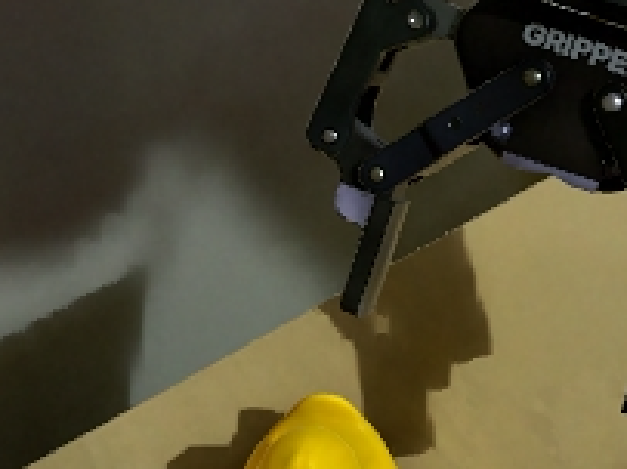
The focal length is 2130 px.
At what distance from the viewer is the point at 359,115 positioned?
67.6cm

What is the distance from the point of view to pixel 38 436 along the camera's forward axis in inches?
55.43

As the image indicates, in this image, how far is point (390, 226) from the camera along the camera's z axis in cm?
66.0

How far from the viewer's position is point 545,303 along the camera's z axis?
2.609ft

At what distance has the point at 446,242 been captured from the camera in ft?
2.667

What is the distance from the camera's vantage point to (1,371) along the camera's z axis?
133.0 cm

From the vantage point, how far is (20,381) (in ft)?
4.426

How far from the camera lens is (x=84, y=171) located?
1.232 m

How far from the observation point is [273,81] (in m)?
1.273
